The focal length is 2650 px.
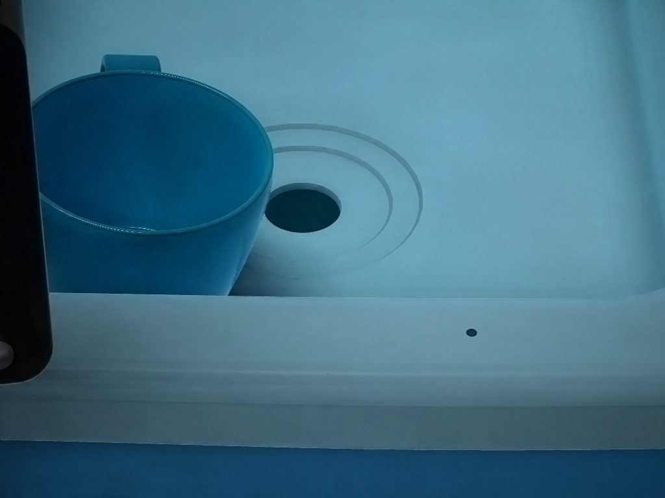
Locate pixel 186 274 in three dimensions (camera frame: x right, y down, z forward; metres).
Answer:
(-0.031, 0.006, 0.568)

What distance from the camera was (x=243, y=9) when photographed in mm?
690

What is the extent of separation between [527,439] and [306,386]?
4.4 centimetres

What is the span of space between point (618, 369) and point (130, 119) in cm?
15.3

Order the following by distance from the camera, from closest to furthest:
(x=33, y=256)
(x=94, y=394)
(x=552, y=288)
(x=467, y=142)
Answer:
(x=33, y=256) < (x=94, y=394) < (x=552, y=288) < (x=467, y=142)

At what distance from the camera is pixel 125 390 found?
50.1cm

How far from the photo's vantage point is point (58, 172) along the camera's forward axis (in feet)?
1.979

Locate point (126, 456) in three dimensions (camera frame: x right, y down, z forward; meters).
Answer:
(-0.041, 0.042, 0.531)

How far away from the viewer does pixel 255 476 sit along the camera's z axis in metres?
0.537

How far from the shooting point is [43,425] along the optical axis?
1.661 ft

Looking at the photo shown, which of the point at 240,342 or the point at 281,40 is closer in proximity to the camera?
the point at 240,342

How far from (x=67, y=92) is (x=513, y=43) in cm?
13.8

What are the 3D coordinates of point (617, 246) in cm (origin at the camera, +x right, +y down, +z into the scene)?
(6.7, -0.1, 61.9)

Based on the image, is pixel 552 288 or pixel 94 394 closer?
pixel 94 394

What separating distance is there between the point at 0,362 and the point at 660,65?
25.5 cm

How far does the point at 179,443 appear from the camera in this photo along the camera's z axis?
50.9 cm

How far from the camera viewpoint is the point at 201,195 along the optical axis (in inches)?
24.05

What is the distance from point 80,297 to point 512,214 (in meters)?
0.146

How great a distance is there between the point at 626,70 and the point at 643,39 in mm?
22

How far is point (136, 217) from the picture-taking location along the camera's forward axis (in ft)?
2.027

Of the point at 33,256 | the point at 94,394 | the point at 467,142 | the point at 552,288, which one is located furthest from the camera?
the point at 467,142

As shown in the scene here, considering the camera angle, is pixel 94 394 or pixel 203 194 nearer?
pixel 94 394

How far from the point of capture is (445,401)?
0.502 m
